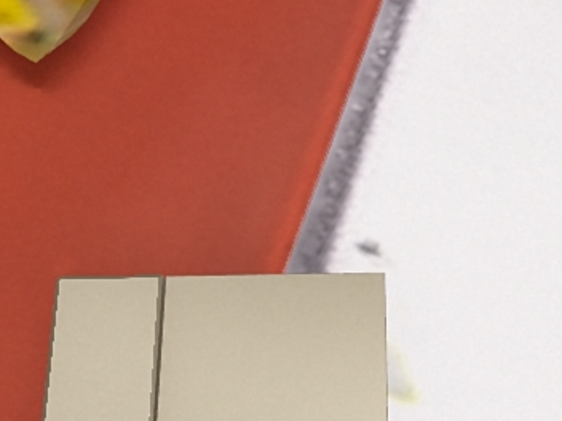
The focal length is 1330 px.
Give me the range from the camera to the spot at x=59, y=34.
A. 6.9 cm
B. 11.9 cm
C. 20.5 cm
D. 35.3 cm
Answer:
B.
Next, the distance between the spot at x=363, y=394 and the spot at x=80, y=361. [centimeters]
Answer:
1.6 cm.
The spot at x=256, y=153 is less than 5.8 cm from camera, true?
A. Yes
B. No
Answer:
B.
